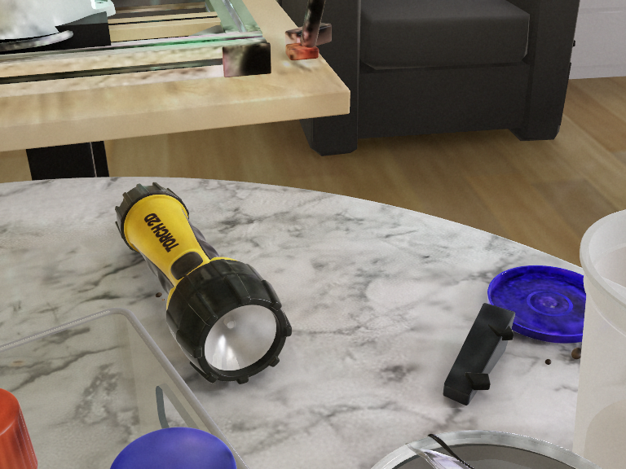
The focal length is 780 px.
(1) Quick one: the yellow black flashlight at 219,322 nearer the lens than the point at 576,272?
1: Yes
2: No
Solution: 1
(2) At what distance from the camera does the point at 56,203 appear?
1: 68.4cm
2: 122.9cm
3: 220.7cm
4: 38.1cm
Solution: 1
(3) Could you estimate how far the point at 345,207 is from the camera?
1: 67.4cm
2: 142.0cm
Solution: 1
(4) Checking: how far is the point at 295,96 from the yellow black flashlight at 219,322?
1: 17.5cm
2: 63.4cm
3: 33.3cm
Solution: 3
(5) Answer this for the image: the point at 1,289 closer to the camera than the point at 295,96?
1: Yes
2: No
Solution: 1
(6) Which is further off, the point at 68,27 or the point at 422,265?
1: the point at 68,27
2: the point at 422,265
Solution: 1
